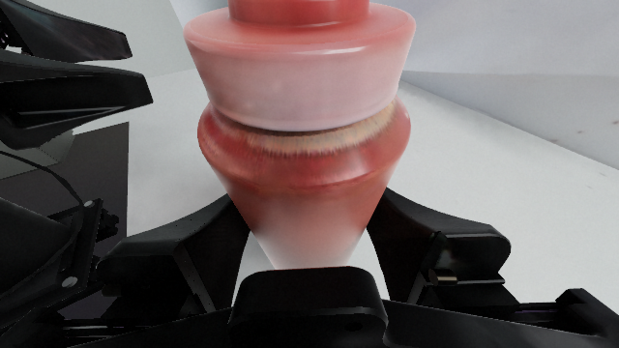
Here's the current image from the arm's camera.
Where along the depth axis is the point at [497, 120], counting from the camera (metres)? 0.400 metres
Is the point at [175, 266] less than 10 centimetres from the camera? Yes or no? yes
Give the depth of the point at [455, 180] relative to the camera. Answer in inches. 11.5 inches
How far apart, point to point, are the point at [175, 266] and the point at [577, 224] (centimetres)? 43.9 centimetres
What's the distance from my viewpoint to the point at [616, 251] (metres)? 0.219 metres
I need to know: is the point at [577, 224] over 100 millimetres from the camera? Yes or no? yes
